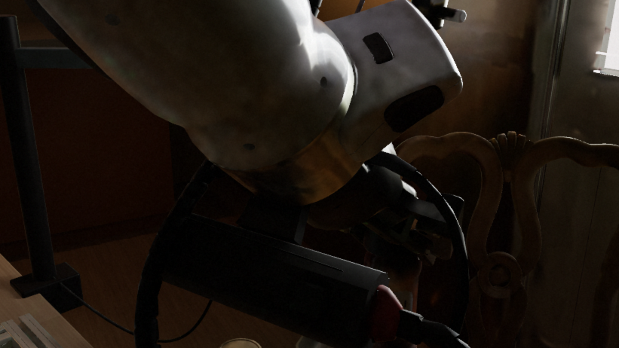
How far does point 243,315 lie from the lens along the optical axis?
2.196 meters

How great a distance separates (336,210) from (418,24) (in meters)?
0.109

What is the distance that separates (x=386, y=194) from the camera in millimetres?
356

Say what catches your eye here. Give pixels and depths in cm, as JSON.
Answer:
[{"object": "chair", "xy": [498, 270], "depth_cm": 114.9}]

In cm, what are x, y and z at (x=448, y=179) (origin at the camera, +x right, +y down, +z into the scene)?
(41.2, 1.7, 179.9)

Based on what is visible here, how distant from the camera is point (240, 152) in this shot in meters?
0.274

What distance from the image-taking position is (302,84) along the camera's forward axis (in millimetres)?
259

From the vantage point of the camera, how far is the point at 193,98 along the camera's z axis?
9.18 inches

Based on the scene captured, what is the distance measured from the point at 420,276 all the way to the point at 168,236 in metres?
1.766

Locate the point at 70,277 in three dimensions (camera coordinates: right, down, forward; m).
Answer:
(-0.379, 0.164, 0.975)

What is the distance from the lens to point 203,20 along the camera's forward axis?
0.208 metres

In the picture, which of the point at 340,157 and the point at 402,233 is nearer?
the point at 340,157

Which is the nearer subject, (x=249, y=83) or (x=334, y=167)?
(x=249, y=83)

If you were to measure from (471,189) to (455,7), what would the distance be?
0.507 meters

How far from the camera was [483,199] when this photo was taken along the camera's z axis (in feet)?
3.754

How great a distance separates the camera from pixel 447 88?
0.973 ft

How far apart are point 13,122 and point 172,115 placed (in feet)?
2.367

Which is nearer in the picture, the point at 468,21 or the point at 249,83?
the point at 249,83
